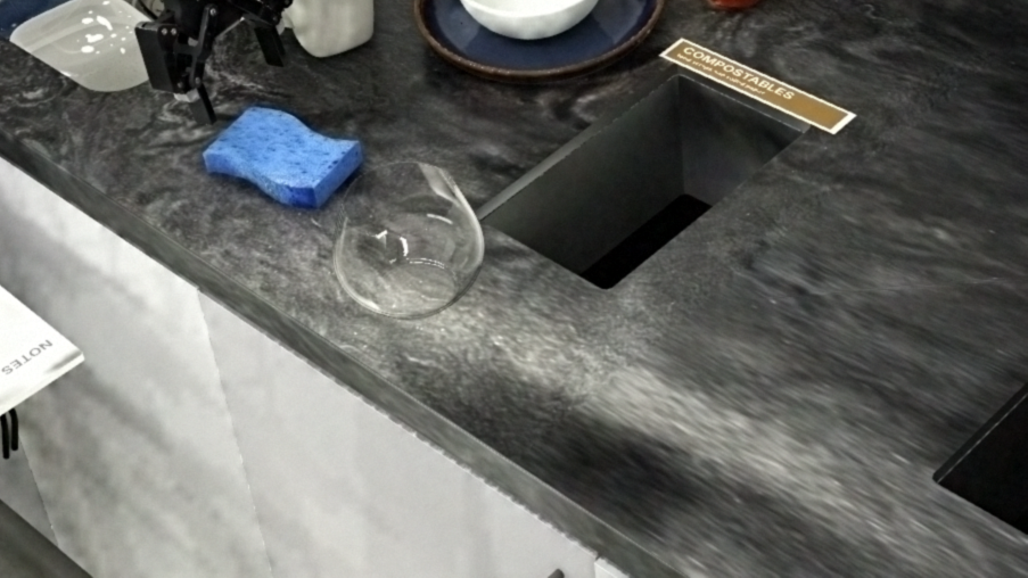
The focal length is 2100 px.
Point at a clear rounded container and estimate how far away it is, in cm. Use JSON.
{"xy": [383, 241], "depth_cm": 155.4}
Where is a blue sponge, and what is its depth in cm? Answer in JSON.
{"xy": [263, 134], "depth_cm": 178.1}
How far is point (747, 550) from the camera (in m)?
1.414
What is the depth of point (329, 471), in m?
1.762
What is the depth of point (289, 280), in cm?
167.5
